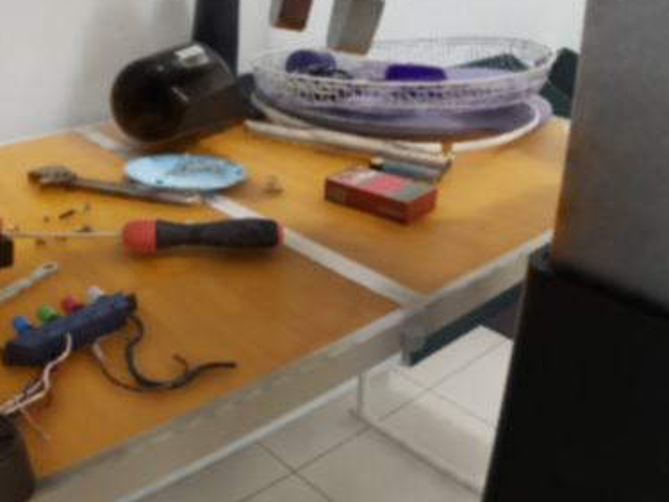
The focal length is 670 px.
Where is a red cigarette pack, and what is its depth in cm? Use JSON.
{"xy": [359, 195], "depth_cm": 60.9}
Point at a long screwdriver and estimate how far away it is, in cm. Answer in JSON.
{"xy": [154, 229], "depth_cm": 49.2}
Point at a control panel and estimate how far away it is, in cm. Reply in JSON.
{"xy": [104, 309], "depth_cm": 39.3}
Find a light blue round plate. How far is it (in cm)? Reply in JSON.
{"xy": [152, 167], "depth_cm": 67.2}
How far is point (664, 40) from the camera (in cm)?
28.1
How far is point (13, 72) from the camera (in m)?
0.751
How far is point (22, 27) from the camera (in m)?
0.742
